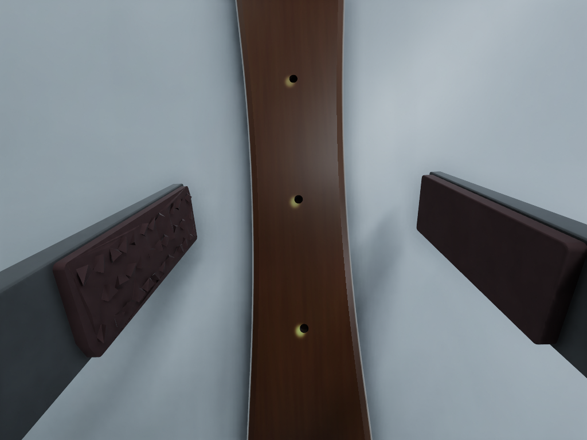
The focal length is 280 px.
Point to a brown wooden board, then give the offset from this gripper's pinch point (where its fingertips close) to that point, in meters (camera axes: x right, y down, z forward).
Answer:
(290,160), offset (-0.005, -0.018, 0.010)

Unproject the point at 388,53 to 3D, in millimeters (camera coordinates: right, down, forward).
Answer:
(42, -73, 124)

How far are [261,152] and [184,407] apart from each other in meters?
0.107

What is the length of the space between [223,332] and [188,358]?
18 mm

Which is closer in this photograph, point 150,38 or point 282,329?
point 282,329

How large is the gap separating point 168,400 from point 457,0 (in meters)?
0.210

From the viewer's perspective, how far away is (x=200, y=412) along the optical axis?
0.116m

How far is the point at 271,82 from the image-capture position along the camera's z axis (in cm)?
11.0

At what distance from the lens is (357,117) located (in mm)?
123

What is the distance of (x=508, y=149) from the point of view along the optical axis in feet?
0.391

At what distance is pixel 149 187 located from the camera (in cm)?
12.4

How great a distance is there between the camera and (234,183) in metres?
0.122

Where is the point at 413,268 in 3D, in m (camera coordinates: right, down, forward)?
(0.049, 0.020, 0.117)

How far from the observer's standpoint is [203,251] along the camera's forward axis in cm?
12.1

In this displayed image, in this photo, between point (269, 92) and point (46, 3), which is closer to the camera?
point (269, 92)

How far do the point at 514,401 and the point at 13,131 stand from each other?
9.47 inches

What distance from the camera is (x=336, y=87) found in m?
0.108
